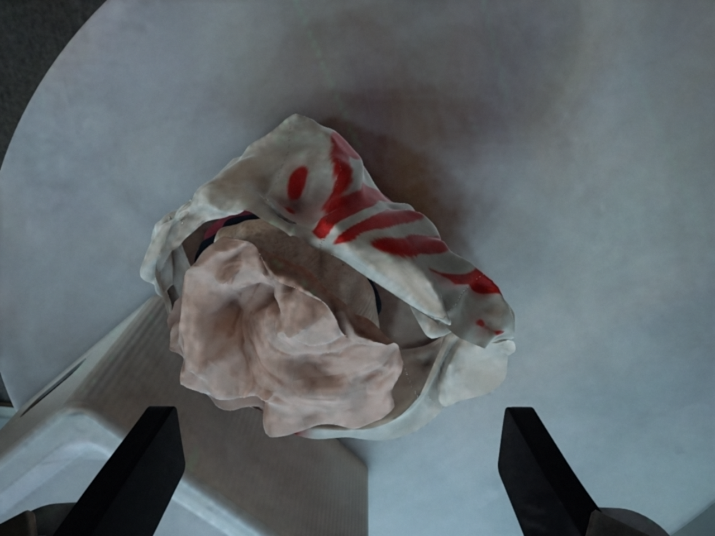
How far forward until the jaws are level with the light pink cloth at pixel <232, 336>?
About 179 millimeters.
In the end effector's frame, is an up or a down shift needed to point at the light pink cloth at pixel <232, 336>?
For pointing at the light pink cloth at pixel <232, 336>, the required vertical shift in the gripper's own frame is down.
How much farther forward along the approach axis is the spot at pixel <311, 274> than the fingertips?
Approx. 177 millimeters.
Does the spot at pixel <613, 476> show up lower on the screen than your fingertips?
Yes.
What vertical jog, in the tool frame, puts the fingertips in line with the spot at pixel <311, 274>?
For the arm to point straight at the spot at pixel <311, 274>, its up/down shift in the gripper's own frame is 24 millimeters down.
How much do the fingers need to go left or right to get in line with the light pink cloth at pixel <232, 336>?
91 millimeters to the left to line up with the light pink cloth at pixel <232, 336>.
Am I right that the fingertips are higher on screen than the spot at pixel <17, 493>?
Yes.
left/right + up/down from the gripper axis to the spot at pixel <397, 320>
Aligning the claw with the spot at pixel <397, 320> in the tool frame takes 48 millimeters to the right and 123 millimeters down.
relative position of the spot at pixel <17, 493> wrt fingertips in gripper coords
278 millimeters to the left, 212 millimeters down and 161 millimeters forward to reach the spot at pixel <17, 493>.
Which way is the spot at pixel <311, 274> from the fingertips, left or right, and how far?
29 millimeters to the left to line up with the spot at pixel <311, 274>.
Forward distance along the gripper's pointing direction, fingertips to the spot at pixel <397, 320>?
The spot at pixel <397, 320>: 303 millimeters.
